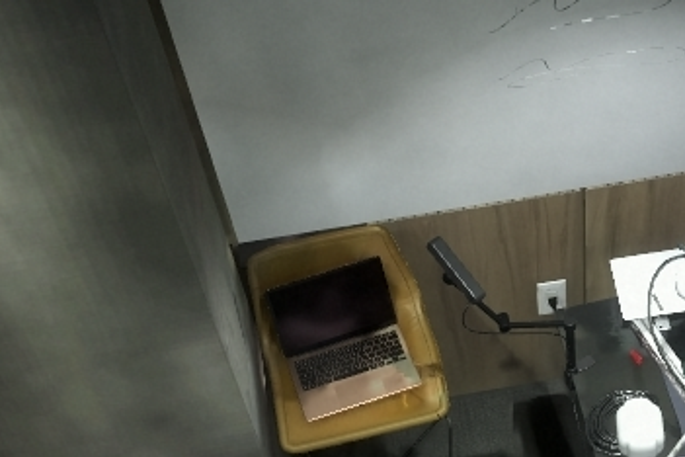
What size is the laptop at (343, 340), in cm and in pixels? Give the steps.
Actual span ~ 35.3 cm
Edges: (321, 273), (364, 404)
Apparent span = sqrt((364 - 321)**2 + (404 - 273)**2) = 138 px
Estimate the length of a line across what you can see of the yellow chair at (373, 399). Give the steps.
Actual span ~ 43.5 cm
Edges: (277, 419), (446, 385)
Apparent span = sqrt((446 - 277)**2 + (419 - 385)**2) = 172 px
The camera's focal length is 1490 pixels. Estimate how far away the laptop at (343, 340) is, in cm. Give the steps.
Depth = focal length * actual span / apparent span = 1490 * 35.3 / 138 = 381.1 cm
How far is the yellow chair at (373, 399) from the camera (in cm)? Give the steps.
Depth = focal length * actual span / apparent span = 1490 * 43.5 / 172 = 376.8 cm
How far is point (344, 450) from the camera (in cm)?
458.2
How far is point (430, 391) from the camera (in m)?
3.80
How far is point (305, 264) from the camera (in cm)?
382.9
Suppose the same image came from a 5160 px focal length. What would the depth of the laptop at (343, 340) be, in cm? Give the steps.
Depth = focal length * actual span / apparent span = 5160 * 35.3 / 138 = 1319.9 cm
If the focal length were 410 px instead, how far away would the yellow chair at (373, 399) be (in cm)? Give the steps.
Depth = focal length * actual span / apparent span = 410 * 43.5 / 172 = 103.7 cm
